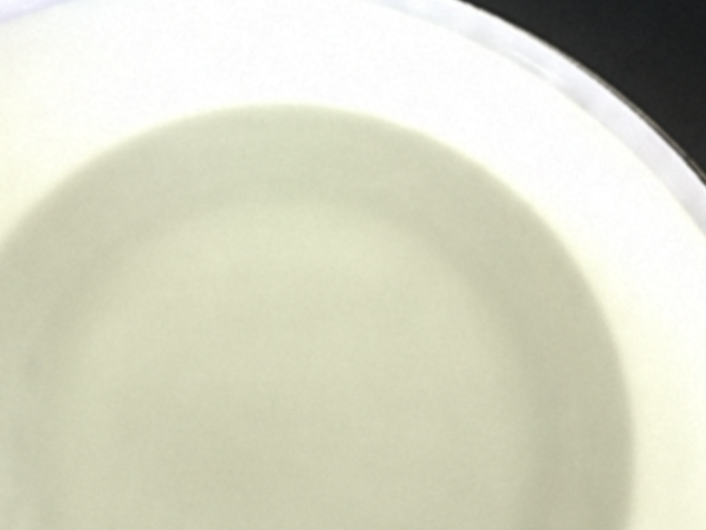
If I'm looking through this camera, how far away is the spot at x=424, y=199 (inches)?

6.3 inches

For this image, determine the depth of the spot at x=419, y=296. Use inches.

6.4 inches

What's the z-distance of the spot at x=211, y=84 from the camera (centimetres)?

13.1 centimetres

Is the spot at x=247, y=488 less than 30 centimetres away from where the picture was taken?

yes

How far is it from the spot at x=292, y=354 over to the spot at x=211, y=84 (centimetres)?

4.4 centimetres

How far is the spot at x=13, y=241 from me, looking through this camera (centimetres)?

15.3 centimetres

